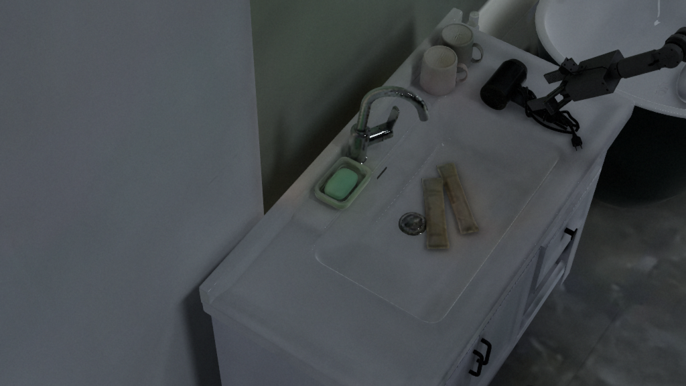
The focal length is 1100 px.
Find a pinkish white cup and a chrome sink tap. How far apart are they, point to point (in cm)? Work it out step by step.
Pinkish white cup: at (435, 72), depth ~ 257.5 cm
Chrome sink tap: at (357, 139), depth ~ 241.5 cm
Difference in the image plane ~ 24.9 cm
Depth difference = 257.5 - 241.5 = 16.0 cm
Total distance = sqrt(difference in the image plane**2 + depth difference**2) = sqrt(24.9**2 + 16.0**2) = 29.6 cm
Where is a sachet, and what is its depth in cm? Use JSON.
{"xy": [460, 212], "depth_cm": 256.9}
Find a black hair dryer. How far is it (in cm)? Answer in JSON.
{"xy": [508, 72], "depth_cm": 258.7}
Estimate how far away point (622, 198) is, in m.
3.302
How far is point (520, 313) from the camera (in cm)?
273.8
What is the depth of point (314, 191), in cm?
241.2
